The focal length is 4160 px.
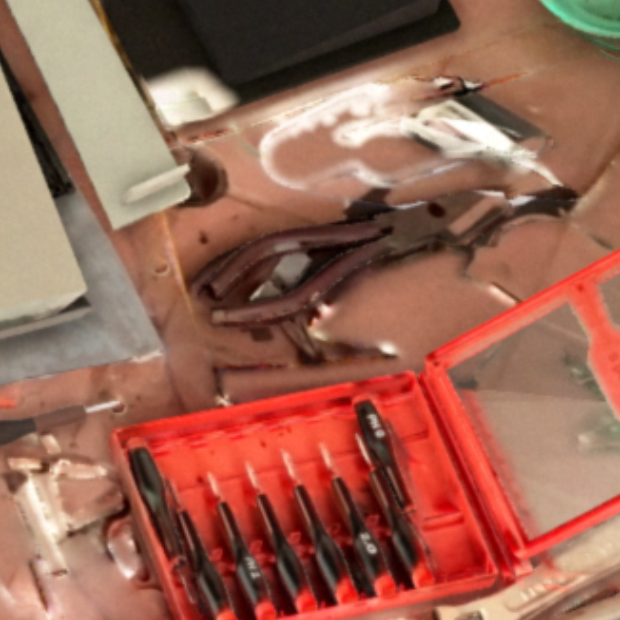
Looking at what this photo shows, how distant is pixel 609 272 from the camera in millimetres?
2343

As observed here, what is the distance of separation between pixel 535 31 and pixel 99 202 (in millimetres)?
307

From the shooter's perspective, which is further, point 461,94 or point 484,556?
point 461,94

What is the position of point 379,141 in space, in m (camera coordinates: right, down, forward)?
(0.041, -0.099, 2.463)

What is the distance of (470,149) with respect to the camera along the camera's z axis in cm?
246.5

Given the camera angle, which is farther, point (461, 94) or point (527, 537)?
point (461, 94)

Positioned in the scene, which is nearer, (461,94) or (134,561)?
(134,561)

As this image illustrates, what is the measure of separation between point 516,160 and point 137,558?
36.5 centimetres

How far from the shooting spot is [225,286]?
7.816ft

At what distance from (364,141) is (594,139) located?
0.14m

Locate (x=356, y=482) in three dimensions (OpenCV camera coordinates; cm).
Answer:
(2.6, 9.7, 234.0)

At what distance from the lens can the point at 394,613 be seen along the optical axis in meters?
2.31

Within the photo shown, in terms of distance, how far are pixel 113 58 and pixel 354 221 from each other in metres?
0.17

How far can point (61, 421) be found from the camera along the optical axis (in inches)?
91.00

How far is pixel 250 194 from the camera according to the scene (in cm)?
242.5

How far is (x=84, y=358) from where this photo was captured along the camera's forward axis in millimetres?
2344

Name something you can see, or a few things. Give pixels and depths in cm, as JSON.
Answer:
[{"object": "adjustable wrench", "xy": [592, 560], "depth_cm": 233.6}]

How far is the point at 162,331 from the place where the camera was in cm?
236.5
